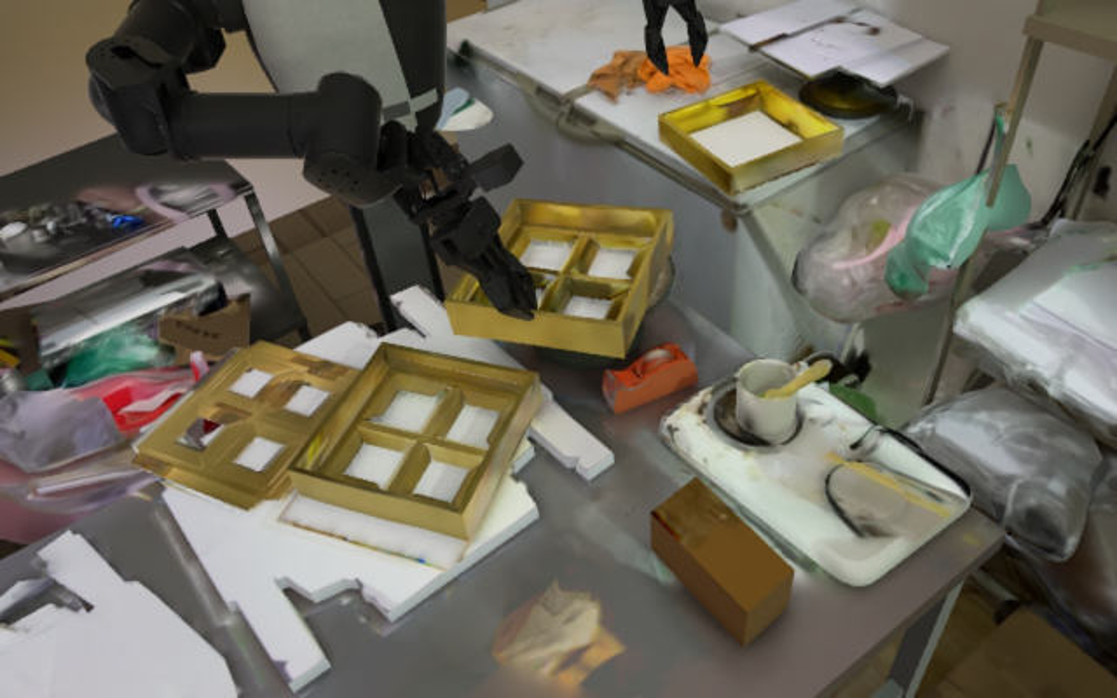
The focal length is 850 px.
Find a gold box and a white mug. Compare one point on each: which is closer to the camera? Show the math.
Gold box: pixel (761, 128), depth ≈ 178.3 cm
White mug: pixel (749, 414), depth ≈ 114.1 cm
Comparison: 114.1 < 178.3
Answer: white mug
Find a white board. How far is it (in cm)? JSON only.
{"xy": [810, 58], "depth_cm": 170.4}
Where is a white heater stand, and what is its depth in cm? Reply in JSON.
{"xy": [920, 498], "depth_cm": 106.8}
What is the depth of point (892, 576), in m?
1.03
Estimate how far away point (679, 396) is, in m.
1.27
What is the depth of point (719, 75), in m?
1.98
